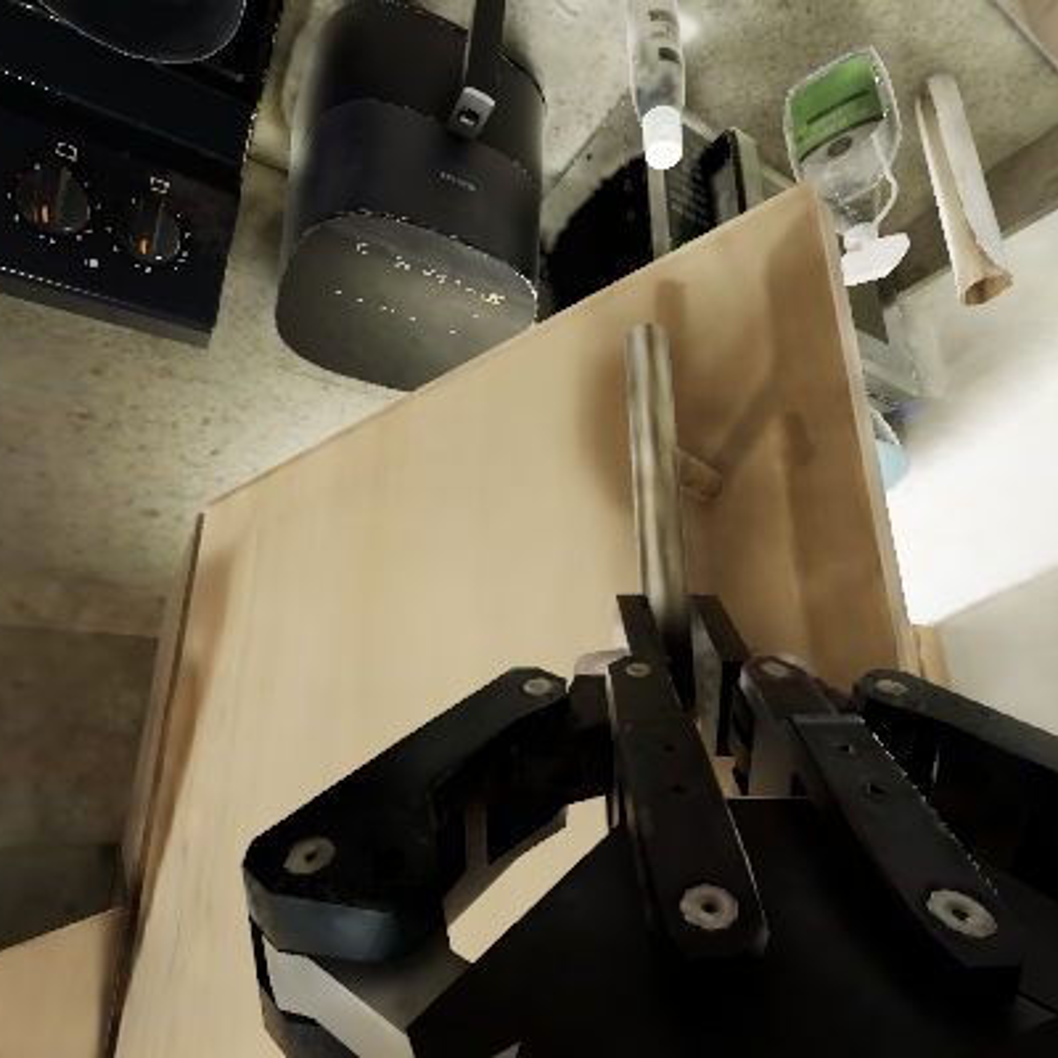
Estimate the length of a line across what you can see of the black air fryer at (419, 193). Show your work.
Physical span ≈ 25.9 cm
Edge pixels: (288, 187), (542, 200)
Apparent span = √((542 − 288)² + (200 − 187)²) = 254 px
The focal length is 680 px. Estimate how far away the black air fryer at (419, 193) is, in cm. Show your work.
Depth = focal length × physical span / apparent span = 680 × 25.9 / 254 = 69.3 cm
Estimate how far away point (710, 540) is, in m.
0.20
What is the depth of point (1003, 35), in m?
0.74
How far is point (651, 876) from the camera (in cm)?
7.2
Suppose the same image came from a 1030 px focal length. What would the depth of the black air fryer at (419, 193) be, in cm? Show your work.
Depth = focal length × physical span / apparent span = 1030 × 25.9 / 254 = 105.0 cm
